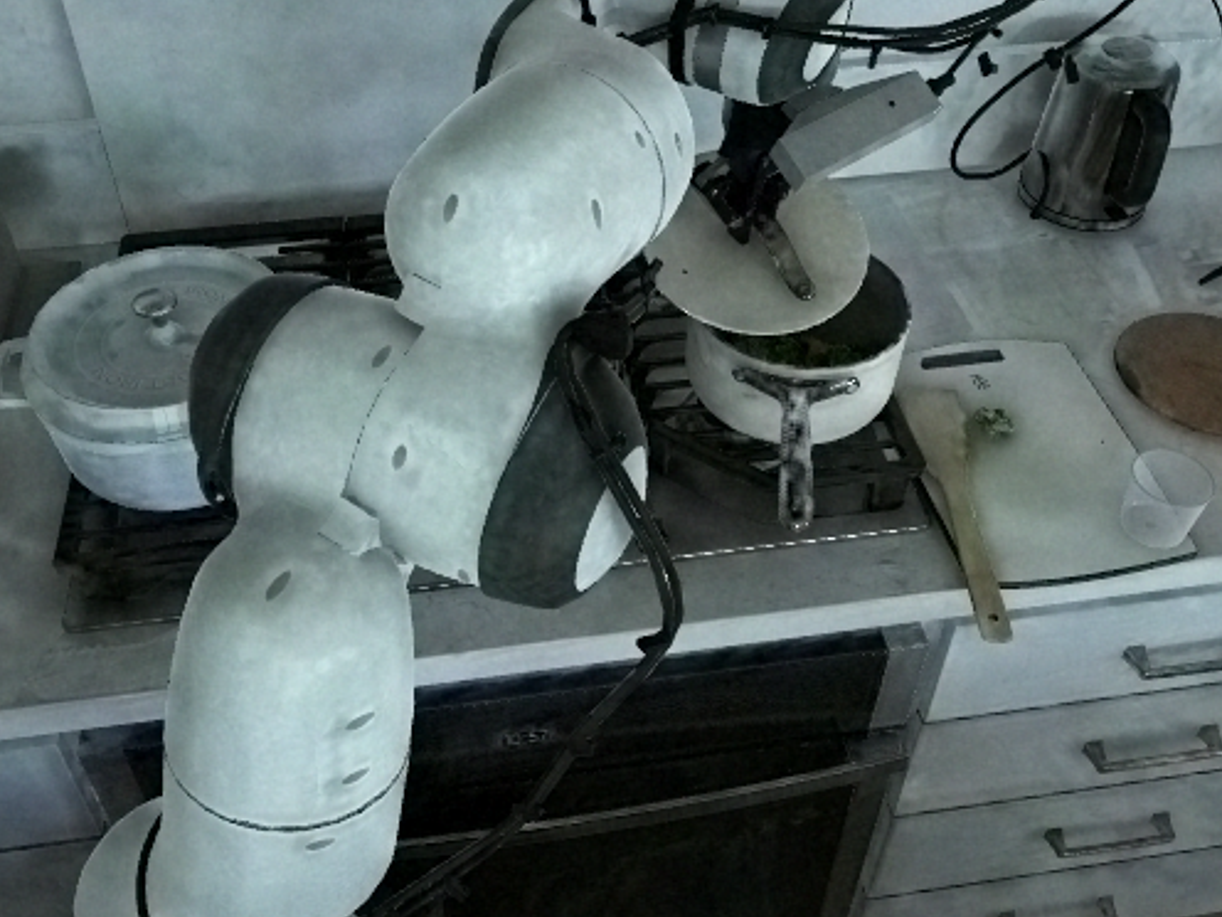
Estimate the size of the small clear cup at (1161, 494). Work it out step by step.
Real size ≈ 8.7 cm
Edges: (1132, 537), (1189, 456)
Size in pixels = √((1189 − 1132)² + (537 − 456)²) = 99 px
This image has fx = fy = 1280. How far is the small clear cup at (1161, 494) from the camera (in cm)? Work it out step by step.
Depth = focal length × real size / size in pixels = 1280 × 8.7 / 99 = 112.5 cm
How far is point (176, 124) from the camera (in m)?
1.405
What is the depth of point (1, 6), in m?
1.312
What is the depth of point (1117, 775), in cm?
142.8
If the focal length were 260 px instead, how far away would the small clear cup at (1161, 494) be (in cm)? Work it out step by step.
Depth = focal length × real size / size in pixels = 260 × 8.7 / 99 = 22.8 cm
